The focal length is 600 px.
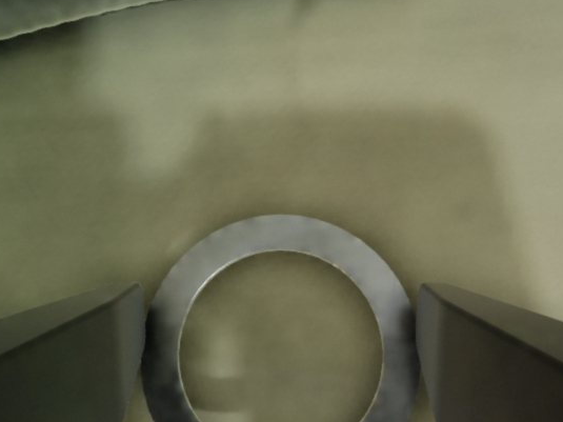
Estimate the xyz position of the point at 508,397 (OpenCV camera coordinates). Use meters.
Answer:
(0.024, 0.019, 0.062)

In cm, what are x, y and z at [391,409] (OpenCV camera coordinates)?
(1.7, 3.1, 9.4)

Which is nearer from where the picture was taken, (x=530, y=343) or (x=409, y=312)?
(x=530, y=343)

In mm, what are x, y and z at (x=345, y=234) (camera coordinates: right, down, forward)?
(11, 4, 100)

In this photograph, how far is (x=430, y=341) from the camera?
0.281ft

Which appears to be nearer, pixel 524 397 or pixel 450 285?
pixel 524 397

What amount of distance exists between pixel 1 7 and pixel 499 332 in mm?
110

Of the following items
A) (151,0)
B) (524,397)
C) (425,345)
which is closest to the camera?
(524,397)

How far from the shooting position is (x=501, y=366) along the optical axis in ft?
0.208

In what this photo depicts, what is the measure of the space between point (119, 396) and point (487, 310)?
0.050 meters

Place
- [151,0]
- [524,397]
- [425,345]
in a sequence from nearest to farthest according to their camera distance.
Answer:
[524,397] → [425,345] → [151,0]

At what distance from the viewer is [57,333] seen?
65 mm

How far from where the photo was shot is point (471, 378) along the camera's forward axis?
0.233 ft

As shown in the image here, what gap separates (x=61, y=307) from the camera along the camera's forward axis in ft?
0.247

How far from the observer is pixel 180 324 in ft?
0.319

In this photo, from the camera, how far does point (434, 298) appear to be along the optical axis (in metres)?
0.084

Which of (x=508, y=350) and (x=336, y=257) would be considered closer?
(x=508, y=350)

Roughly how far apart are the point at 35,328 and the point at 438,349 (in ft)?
0.167

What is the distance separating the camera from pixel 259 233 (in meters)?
0.101

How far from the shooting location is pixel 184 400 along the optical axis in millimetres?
95

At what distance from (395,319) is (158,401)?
4.0 cm

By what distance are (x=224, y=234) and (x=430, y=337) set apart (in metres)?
0.037
